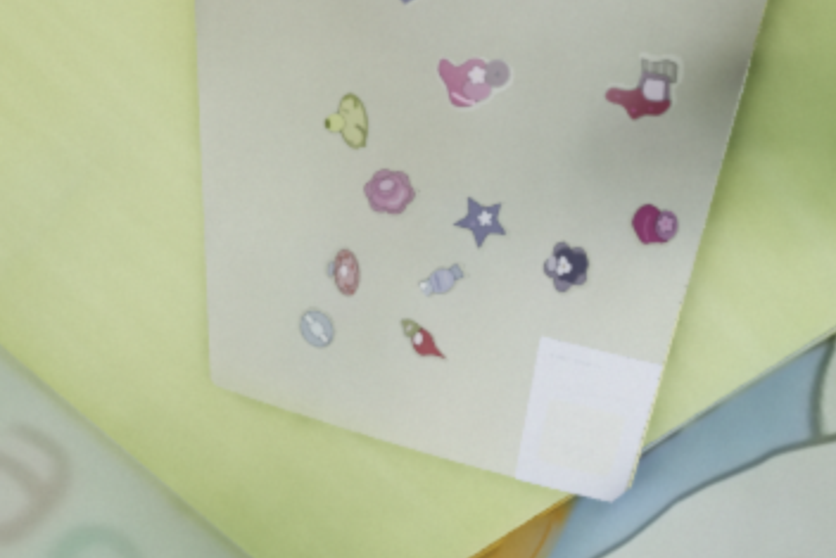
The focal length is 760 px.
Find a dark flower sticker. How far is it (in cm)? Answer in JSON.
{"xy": [573, 274], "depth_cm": 36.2}
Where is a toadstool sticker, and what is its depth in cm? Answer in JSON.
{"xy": [670, 74], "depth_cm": 31.8}
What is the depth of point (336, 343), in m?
0.408
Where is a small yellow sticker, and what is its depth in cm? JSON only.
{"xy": [350, 105], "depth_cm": 35.1}
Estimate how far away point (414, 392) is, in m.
0.409
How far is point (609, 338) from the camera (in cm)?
37.3
